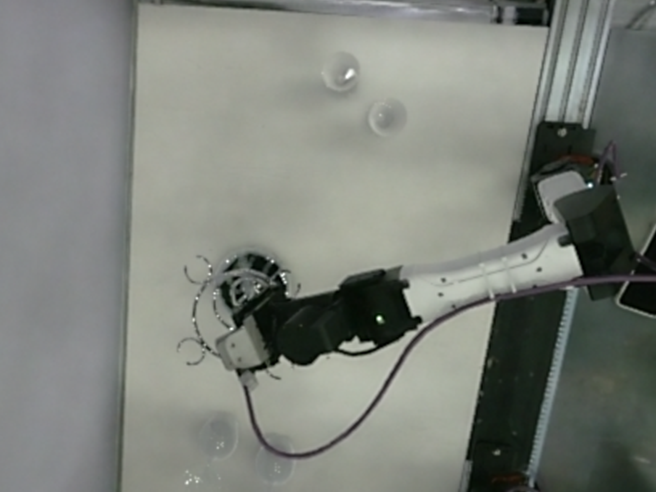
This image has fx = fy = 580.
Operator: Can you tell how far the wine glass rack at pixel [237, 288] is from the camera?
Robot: Around 111.4cm.
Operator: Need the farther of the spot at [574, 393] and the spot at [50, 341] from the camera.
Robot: The spot at [574, 393], it's more distant.
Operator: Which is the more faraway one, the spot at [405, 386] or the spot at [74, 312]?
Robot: It's the spot at [405, 386].
